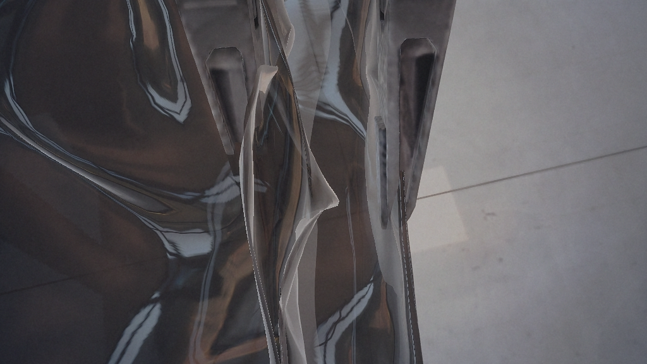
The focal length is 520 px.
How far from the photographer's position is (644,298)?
1.625ft

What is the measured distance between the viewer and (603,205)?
0.537 m

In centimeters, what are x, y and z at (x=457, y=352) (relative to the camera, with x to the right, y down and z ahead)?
(12.3, 15.6, 47.8)

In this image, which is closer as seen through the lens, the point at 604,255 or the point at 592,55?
the point at 604,255

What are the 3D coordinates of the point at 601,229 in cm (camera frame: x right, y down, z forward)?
(28.1, 4.7, 52.6)

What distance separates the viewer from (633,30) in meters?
0.633

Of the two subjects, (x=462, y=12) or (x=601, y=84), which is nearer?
(x=601, y=84)

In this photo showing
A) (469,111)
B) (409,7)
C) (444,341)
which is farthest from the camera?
(469,111)

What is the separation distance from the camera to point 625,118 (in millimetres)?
581

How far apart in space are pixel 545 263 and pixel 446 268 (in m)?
0.098

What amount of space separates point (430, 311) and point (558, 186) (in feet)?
0.637

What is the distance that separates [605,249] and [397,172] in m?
0.466

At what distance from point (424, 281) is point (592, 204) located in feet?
0.643

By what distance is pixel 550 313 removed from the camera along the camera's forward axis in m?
0.491

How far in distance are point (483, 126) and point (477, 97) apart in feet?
0.130

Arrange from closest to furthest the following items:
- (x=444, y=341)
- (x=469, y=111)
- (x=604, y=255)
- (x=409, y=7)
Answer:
1. (x=409, y=7)
2. (x=444, y=341)
3. (x=604, y=255)
4. (x=469, y=111)

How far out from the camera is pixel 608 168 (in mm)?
555

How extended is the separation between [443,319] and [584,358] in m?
0.129

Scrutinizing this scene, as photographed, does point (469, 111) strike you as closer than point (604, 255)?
No

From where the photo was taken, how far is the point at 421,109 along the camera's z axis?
13.1 cm

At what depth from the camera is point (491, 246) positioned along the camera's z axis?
52.1 cm

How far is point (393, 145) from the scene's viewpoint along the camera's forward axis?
132 mm

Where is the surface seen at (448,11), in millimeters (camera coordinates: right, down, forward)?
(28, -38, 115)
